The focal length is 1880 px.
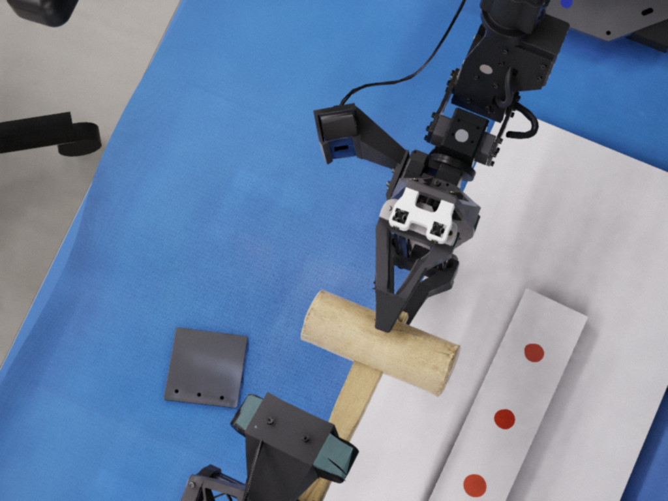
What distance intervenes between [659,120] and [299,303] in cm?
35.3

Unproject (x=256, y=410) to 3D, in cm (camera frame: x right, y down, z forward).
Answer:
(-5.5, 11.2, 131.8)

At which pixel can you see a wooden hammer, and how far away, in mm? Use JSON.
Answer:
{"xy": [413, 365], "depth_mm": 1436}

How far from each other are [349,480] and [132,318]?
9.21 inches

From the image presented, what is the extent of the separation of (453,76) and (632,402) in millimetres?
310

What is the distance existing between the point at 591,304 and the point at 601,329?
0.076 feet

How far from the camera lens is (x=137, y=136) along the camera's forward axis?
164.8 centimetres

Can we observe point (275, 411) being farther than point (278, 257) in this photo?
No

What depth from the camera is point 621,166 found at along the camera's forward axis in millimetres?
1612

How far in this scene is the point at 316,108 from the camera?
1651 mm

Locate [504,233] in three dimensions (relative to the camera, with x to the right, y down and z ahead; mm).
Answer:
(145, -15, 1598)

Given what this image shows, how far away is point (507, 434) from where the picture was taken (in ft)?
5.029

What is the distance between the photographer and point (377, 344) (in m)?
1.440

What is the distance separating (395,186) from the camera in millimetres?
1484

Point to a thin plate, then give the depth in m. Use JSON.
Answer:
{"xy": [204, 372], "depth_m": 1.585}

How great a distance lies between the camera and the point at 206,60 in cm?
166.6

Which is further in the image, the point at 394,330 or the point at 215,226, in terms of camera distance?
the point at 215,226

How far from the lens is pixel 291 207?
5.335ft

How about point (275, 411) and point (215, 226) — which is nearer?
point (275, 411)
